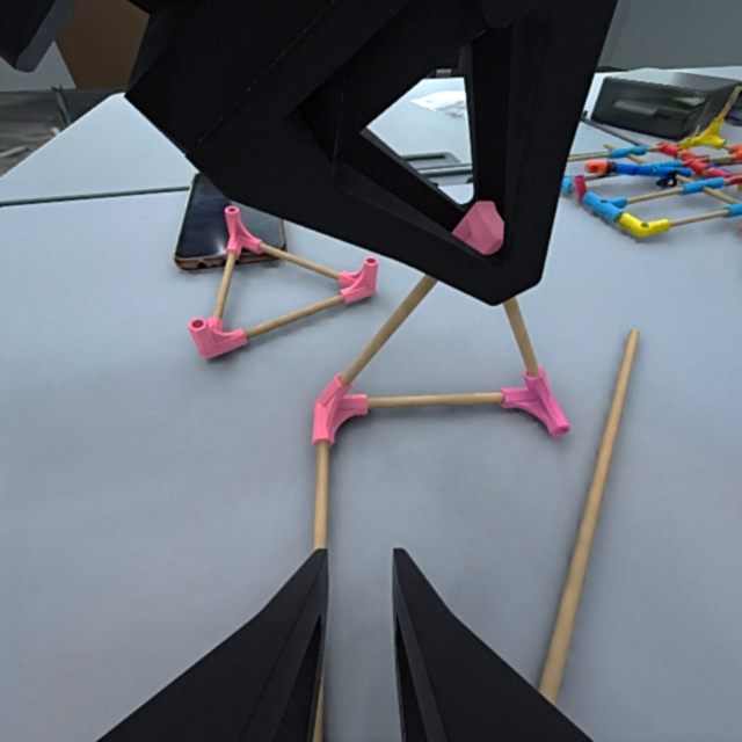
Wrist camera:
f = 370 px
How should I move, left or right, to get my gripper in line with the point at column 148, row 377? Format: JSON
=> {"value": "left"}
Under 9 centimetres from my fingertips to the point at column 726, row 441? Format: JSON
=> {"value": false}
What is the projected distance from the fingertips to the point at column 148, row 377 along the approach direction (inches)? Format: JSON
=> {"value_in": 4}
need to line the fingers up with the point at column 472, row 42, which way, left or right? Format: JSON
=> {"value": "right"}
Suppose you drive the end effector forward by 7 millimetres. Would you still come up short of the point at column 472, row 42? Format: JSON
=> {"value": true}
